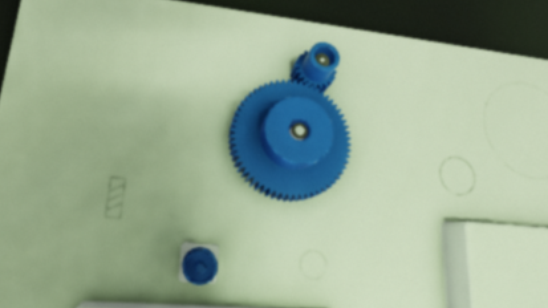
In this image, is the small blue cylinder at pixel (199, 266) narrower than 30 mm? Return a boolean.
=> True
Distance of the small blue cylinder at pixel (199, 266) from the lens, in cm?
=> Around 10.5 cm.
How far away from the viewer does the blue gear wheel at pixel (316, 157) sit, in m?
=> I'd say 0.133 m.
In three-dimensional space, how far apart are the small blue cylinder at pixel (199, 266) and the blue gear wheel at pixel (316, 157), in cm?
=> About 7.2 cm apart.
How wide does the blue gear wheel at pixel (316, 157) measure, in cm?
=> 6.1 cm, roughly.
